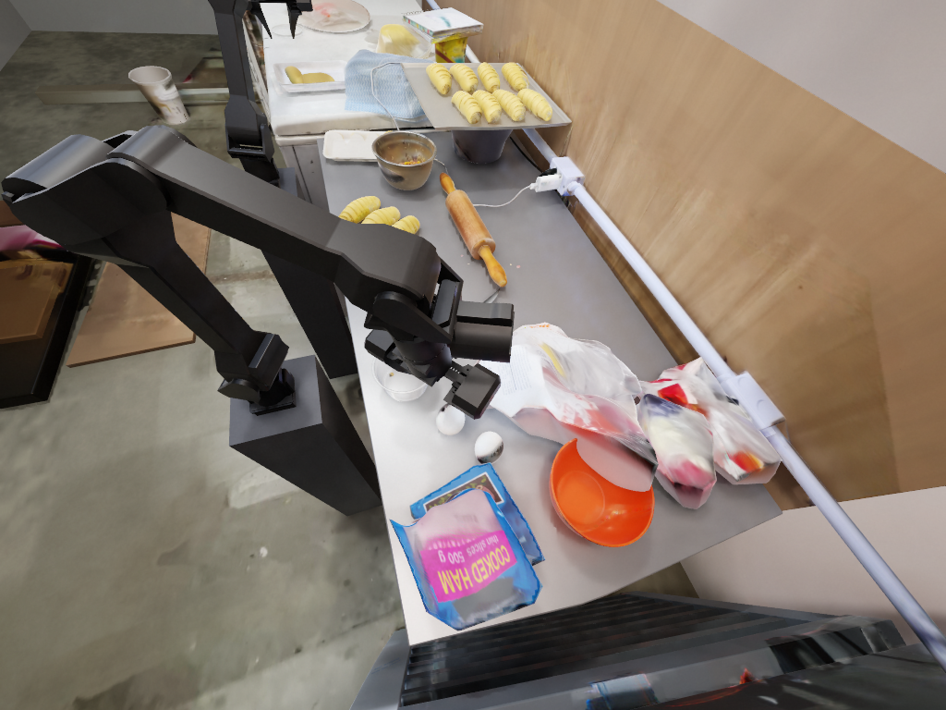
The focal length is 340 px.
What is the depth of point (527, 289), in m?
0.785
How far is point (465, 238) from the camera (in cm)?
80.3
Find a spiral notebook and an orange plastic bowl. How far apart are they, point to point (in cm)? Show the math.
Spiral notebook: pixel (447, 25), depth ≈ 106.2 cm
Orange plastic bowl: pixel (582, 494), depth ≈ 55.6 cm
Difference in the image plane ≈ 128.1 cm
Depth difference = 106.2 - 55.6 = 50.6 cm
Straight-line distance = sqrt(difference in the image plane^2 + depth difference^2) = sqrt(128.1^2 + 50.6^2) = 137.7 cm
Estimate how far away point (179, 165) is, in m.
0.231
